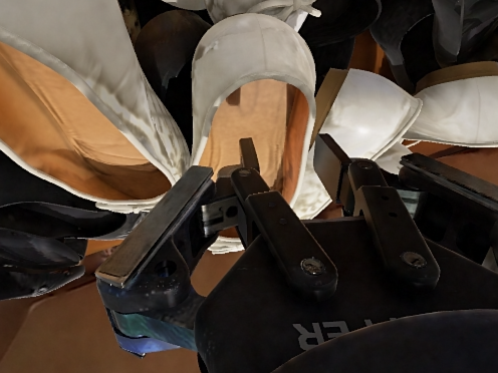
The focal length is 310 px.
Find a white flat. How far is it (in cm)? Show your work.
Pixel: (471, 116)
Edge pixels: (457, 65), (457, 145)
Span in pixels = 145 - 65 = 80 px
True span: about 6.7 cm
Depth = focal length * true span / span in pixels = 310 * 6.7 / 80 = 26.0 cm
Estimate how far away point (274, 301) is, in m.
0.074
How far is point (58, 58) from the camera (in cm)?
8.6
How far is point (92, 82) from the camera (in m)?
0.101
